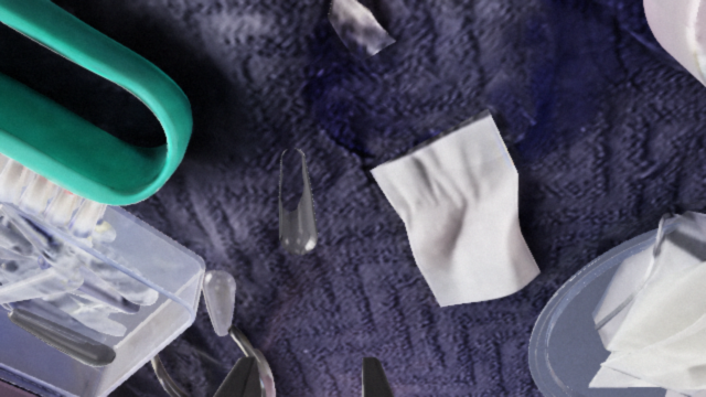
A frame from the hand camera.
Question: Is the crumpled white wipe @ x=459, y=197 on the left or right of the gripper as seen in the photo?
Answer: right

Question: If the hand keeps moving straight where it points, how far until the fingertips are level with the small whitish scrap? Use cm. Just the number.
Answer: 5

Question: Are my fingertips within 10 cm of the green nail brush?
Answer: Yes.

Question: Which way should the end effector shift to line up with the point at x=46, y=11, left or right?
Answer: left

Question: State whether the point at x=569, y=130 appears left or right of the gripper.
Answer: right

